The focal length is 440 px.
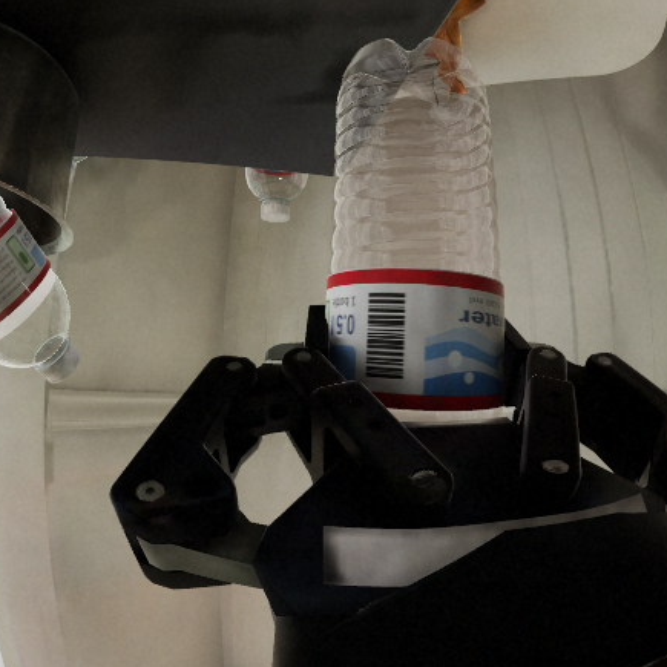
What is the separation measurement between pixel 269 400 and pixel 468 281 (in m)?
0.067

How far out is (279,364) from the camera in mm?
129

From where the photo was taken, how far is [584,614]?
0.098 feet

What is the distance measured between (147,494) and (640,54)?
58.0 centimetres

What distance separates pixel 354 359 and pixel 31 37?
19.6cm

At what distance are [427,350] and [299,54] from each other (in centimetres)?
13.9

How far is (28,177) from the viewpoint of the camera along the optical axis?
13.5 cm

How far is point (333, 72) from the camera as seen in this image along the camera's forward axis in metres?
0.177

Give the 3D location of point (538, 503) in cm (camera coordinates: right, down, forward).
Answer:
(3.8, 3.3, 7.2)

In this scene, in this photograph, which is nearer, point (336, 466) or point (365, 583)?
point (365, 583)

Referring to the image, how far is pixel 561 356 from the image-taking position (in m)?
0.120

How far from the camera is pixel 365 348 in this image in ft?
0.421

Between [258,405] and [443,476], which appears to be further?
[258,405]

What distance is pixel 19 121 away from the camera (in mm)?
126

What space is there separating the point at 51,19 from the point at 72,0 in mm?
17

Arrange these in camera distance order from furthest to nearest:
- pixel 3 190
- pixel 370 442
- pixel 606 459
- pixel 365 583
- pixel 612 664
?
pixel 3 190 → pixel 606 459 → pixel 370 442 → pixel 365 583 → pixel 612 664

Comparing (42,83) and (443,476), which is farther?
(42,83)

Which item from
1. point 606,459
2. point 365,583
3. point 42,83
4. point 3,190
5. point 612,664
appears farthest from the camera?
point 3,190

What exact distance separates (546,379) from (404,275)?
0.050 m

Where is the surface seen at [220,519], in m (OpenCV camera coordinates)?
(-0.020, 0.033, 0.072)

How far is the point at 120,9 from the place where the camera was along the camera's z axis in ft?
0.413

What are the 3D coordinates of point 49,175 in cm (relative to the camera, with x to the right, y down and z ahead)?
(-12.1, -6.4, 15.0)

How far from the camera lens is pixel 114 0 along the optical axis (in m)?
0.120
